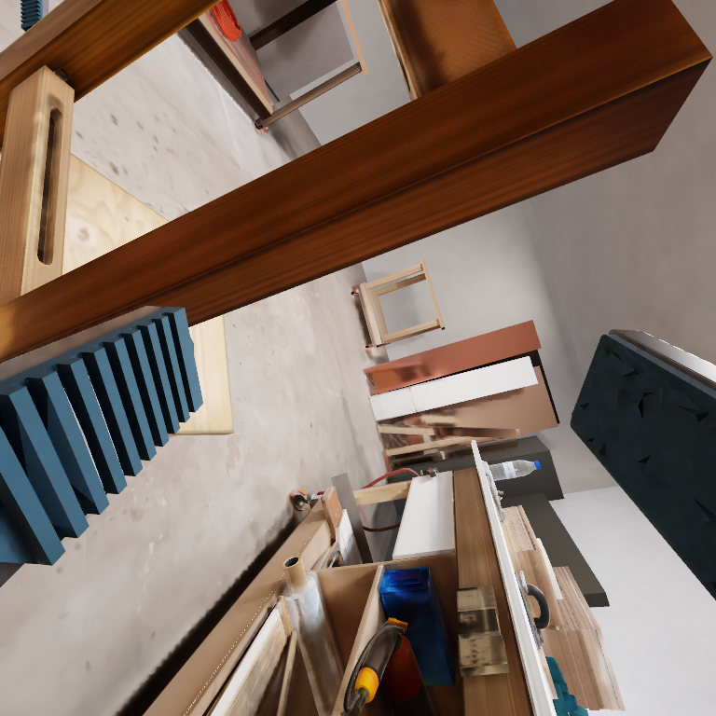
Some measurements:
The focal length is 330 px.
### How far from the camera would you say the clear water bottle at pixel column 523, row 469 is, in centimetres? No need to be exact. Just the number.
130

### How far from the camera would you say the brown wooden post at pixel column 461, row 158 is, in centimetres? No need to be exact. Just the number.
14

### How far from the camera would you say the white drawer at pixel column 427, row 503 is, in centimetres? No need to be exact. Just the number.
115

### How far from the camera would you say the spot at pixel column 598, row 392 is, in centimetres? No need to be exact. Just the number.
6

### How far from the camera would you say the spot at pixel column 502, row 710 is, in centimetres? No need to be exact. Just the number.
47

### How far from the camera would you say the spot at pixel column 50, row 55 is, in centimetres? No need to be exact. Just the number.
31

